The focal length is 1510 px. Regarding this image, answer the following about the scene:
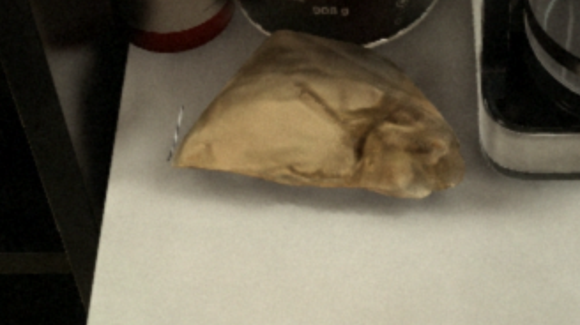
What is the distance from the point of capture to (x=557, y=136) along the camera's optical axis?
0.95 m

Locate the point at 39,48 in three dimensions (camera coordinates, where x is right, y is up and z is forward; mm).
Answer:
(-151, 69, 905)

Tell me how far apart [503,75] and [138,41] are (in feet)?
0.88

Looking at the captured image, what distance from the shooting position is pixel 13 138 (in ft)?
3.96

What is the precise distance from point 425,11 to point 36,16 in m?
0.32

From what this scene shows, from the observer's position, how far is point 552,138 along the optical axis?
0.95 metres

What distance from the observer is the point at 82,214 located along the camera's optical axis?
1.04 m

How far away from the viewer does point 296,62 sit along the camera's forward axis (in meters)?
0.97

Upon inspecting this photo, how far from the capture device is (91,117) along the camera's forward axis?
3.407 feet

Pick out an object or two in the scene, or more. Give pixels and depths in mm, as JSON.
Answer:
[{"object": "brown paper bag", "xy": [299, 126], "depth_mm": 961}, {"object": "silver coffee tin", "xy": [156, 9], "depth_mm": 1049}]

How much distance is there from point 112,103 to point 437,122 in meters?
0.27

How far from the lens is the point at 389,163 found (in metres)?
0.96

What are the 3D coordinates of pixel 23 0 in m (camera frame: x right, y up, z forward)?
(-0.155, 0.094, 0.872)

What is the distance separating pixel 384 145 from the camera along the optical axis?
964mm
